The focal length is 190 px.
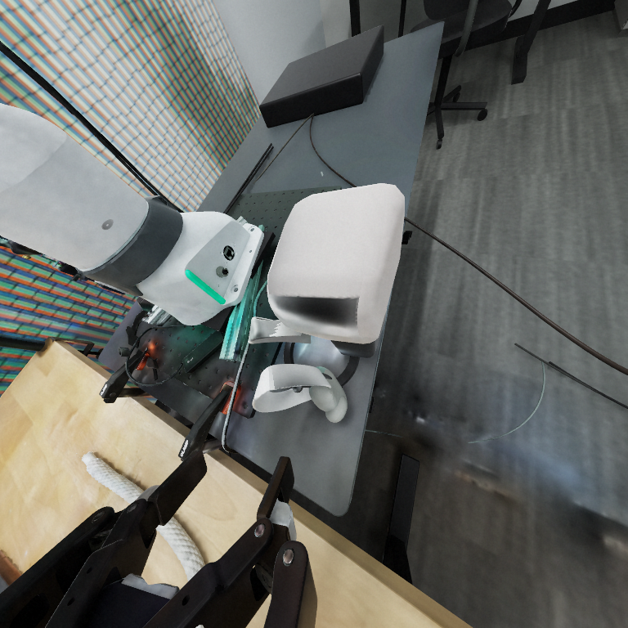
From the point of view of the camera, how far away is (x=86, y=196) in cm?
16.8

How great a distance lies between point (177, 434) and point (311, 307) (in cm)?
36.5

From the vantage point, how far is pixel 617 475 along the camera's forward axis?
23.55 inches

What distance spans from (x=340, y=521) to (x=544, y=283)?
53.95 inches

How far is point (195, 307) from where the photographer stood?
287 mm

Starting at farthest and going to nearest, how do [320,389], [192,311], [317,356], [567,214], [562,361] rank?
[567,214] > [562,361] > [192,311] > [317,356] > [320,389]

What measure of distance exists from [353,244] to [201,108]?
5.213 feet

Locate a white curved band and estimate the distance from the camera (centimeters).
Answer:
[311, 378], 17.2 centimeters

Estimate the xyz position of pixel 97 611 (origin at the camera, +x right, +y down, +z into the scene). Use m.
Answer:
(-0.089, 0.122, 0.077)

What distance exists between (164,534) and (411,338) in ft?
3.243

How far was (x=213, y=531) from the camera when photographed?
235mm

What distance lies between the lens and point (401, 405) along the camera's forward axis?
838mm

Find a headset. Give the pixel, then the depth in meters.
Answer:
(338, 232), 0.079 meters

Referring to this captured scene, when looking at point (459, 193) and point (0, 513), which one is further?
point (459, 193)

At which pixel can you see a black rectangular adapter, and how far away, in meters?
(194, 357), 0.311 meters

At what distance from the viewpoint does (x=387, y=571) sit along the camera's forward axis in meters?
0.192

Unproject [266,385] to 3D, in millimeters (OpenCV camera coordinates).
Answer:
(-35, 53, 138)

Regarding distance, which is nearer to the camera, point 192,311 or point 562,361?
point 192,311

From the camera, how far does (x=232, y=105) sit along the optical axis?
46.18 inches

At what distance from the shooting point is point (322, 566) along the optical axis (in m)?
0.194
